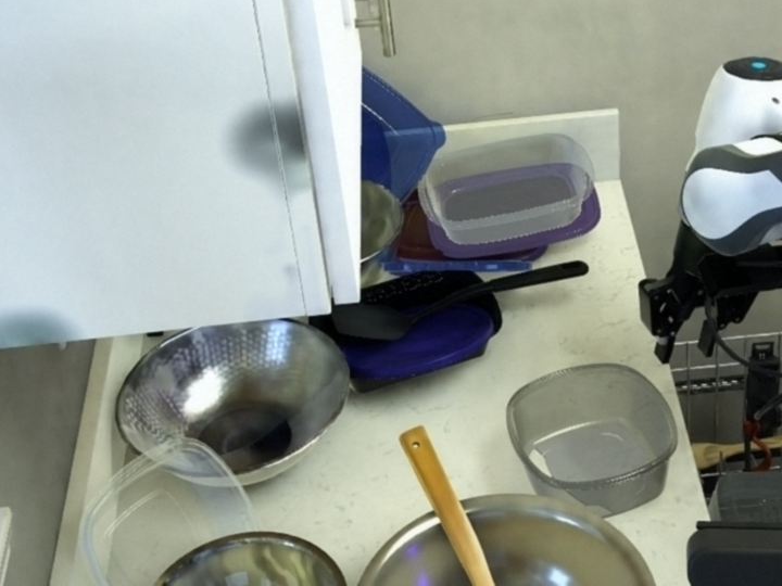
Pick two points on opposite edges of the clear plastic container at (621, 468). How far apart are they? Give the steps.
True span ≈ 17.2 cm
Edge pixels: (524, 468), (671, 409)
Span in pixels = √((671 − 524)² + (468 − 409)²) = 158 px
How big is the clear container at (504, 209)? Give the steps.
True span ≈ 22.5 cm
Edge pixels: (422, 206), (593, 172)
Span in pixels = √((593 − 422)² + (206 − 172)²) = 174 px
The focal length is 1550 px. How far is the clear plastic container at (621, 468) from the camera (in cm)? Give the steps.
Distance = focal length × true span ÷ span in pixels = 1550 × 17.2 ÷ 158 = 168.7 cm
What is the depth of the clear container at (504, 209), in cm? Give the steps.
Distance = focal length × true span ÷ span in pixels = 1550 × 22.5 ÷ 174 = 200.4 cm
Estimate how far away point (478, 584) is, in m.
1.479
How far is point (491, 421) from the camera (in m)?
1.759
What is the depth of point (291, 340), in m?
1.804
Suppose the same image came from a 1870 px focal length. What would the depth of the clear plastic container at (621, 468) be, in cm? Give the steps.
Distance = focal length × true span ÷ span in pixels = 1870 × 17.2 ÷ 158 = 203.6 cm
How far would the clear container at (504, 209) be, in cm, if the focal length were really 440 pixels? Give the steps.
Distance = focal length × true span ÷ span in pixels = 440 × 22.5 ÷ 174 = 56.9 cm
